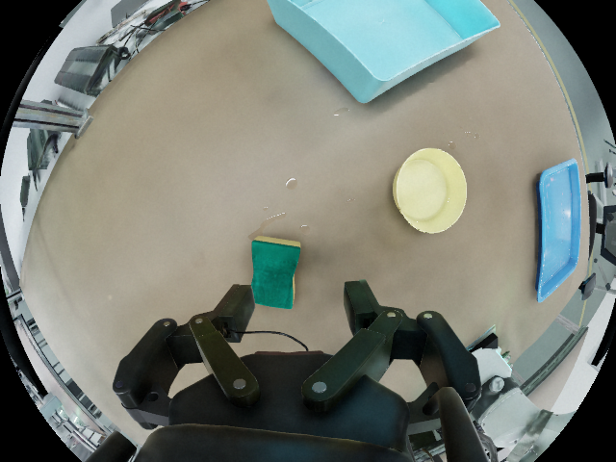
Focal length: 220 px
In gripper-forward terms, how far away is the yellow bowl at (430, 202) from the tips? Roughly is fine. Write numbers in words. Fifteen centimetres
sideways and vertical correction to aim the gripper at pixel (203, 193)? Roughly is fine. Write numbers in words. Sixteen centimetres to the left, eight centimetres up
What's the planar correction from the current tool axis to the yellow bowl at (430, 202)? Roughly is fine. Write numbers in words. Nineteen centimetres to the right, seven centimetres up
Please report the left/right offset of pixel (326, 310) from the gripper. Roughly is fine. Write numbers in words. Four centimetres to the right
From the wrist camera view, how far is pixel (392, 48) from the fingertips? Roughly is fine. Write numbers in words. Thirty-nine centimetres
